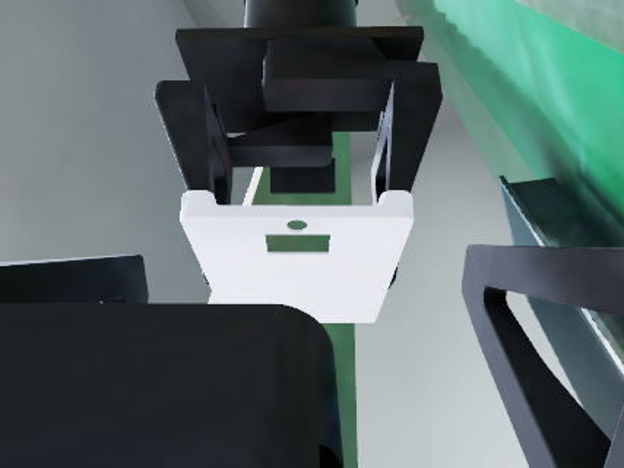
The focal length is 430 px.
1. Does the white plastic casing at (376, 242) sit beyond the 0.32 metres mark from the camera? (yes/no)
No
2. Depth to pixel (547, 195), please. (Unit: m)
It's about 0.766 metres away.
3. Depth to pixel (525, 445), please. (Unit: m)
It's about 0.089 metres away.
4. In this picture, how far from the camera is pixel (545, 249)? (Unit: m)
I'd estimate 0.081 metres.
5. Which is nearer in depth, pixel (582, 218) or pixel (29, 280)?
Should be pixel (29, 280).
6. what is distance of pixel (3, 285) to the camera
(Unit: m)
Roughly 0.068 metres from the viewpoint.
